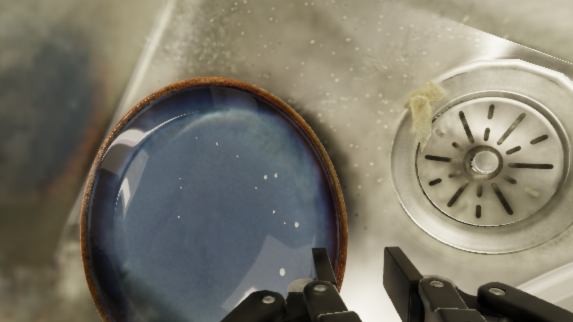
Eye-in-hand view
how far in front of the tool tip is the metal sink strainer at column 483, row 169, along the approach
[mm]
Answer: About 55 millimeters
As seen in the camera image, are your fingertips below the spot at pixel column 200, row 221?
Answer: Yes
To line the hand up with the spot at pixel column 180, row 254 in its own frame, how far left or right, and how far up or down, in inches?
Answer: Left: 4.5 inches; down: 1.3 inches
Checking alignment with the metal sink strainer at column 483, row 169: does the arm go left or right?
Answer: Right
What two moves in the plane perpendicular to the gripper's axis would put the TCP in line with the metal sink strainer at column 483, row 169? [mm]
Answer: Right: 91 millimeters; up: 38 millimeters
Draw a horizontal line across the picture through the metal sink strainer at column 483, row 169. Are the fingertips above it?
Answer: No
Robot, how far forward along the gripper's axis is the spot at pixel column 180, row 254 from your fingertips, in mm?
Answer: About 94 millimeters
